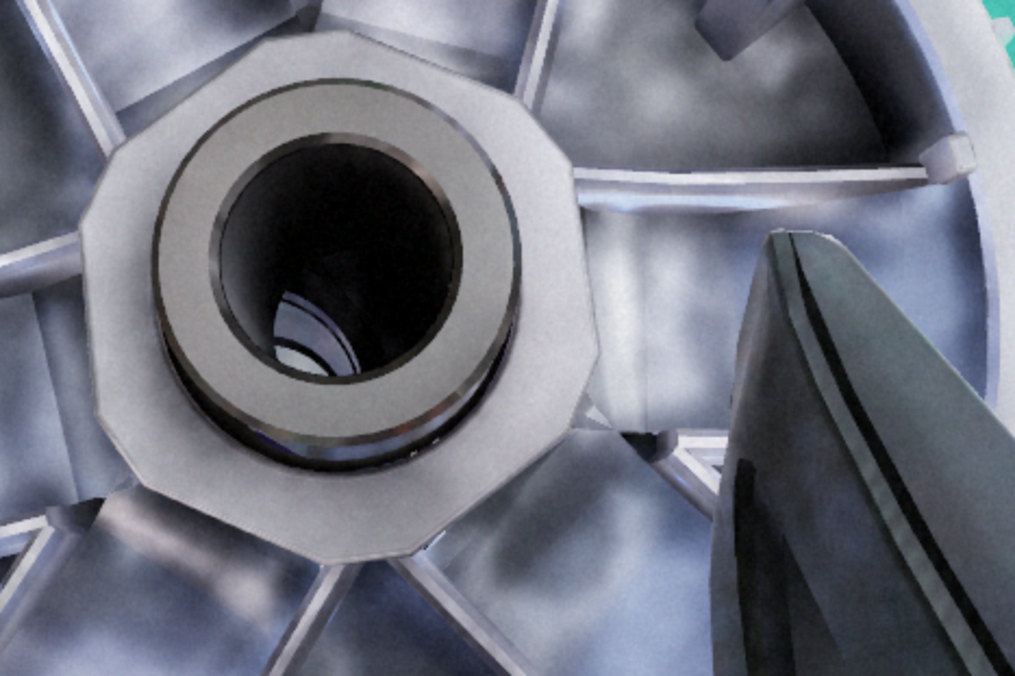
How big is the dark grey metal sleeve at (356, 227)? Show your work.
Actual size ~ 2.4 cm
Edge pixels: (243, 421), (431, 102)
Size in pixels = sqrt((431 - 243)**2 + (421 - 102)**2) = 370 px
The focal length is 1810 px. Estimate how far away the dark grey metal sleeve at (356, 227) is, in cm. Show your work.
Distance = focal length * actual size / size in pixels = 1810 * 2.4 / 370 = 11.7 cm
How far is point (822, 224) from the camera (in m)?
0.144
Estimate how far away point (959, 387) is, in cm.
8.4
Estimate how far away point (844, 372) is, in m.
0.086
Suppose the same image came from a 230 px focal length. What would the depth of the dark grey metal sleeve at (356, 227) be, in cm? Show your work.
Distance = focal length * actual size / size in pixels = 230 * 2.4 / 370 = 1.5 cm
